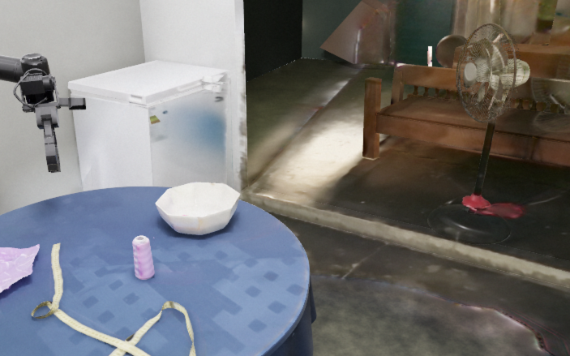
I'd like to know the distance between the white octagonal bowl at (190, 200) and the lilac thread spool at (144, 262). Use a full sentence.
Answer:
The segment joining the white octagonal bowl at (190, 200) and the lilac thread spool at (144, 262) has a length of 0.39 m.
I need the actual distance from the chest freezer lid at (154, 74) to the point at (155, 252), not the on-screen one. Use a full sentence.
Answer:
The Euclidean distance from the chest freezer lid at (154, 74) to the point at (155, 252) measures 1.69 m.
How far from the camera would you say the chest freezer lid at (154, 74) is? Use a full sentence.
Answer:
The chest freezer lid at (154, 74) lies at roughly 2.96 m from the camera.
